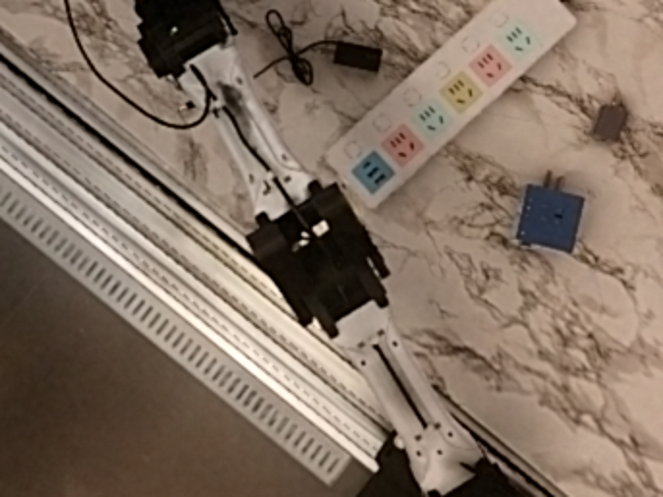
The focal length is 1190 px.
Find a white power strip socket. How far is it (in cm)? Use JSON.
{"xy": [461, 72], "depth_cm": 125.7}
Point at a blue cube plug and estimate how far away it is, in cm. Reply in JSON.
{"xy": [557, 213], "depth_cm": 120.5}
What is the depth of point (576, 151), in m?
1.274
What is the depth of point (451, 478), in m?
1.074
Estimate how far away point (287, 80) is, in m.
1.291
